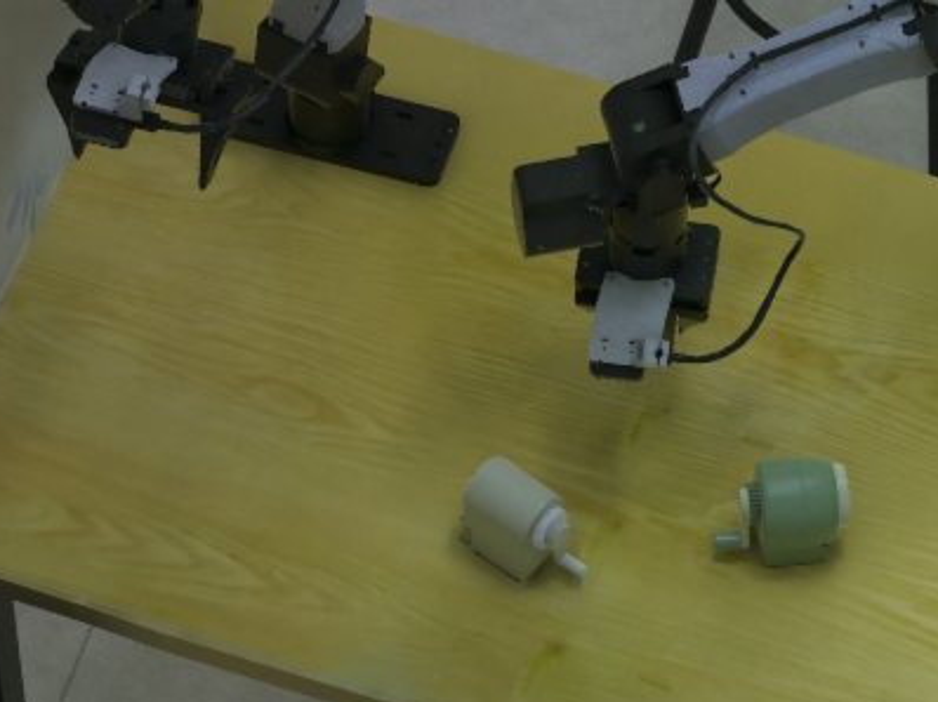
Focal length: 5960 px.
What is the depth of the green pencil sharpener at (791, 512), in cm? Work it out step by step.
Actual span ≈ 8.4 cm
Endpoints: (738, 512), (850, 512)
Span in the image = 850 - 738 = 112 px
Distance = focal length * actual span / span in the image = 5960 * 8.4 / 112 = 447.0 cm
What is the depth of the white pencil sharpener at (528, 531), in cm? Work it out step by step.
Actual span ≈ 11.0 cm
Endpoints: (466, 487), (584, 571)
Span in the image = sqrt((584 - 466)^2 + (571 - 487)^2) = 145 px
Distance = focal length * actual span / span in the image = 5960 * 11.0 / 145 = 452.1 cm
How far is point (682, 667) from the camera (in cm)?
444.1
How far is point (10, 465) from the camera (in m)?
4.537
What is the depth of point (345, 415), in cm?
456.6
